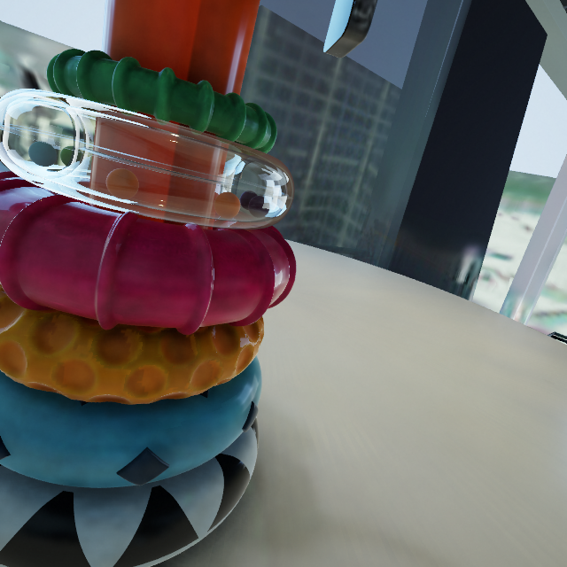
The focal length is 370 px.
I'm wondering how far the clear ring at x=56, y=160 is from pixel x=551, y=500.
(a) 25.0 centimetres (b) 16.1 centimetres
a
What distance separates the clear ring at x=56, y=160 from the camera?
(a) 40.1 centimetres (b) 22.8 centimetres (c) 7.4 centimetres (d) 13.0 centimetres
c
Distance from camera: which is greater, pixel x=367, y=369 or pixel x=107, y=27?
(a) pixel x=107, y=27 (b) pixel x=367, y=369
b
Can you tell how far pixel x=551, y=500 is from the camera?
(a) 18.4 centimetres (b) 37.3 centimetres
a
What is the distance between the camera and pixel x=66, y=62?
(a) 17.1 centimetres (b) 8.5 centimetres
b
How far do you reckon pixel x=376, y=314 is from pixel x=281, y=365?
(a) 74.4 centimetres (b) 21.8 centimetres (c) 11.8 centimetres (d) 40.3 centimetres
b
